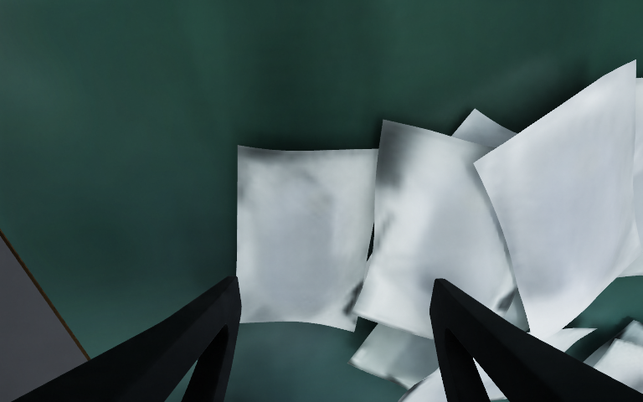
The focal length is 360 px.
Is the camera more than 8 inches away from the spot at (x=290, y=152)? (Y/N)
N
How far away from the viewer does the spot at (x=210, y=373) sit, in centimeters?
~9.5 centimeters
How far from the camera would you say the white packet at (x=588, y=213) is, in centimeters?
~12.0 centimeters
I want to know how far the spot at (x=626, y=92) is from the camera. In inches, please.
~4.3 inches
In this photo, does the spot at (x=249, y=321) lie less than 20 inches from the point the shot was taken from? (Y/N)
Y
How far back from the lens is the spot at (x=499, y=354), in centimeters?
~7.0 centimeters
